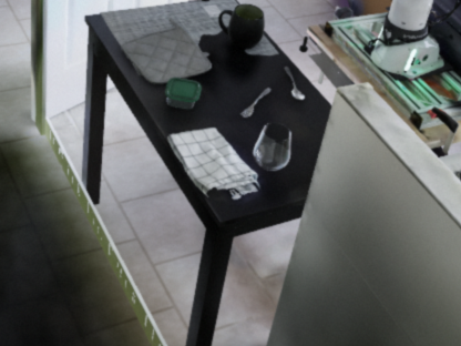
the grey quilted pot holder at pixel (149, 52) camera range: 2.4 meters
the black mug at pixel (248, 16) observed depth: 2.5 meters
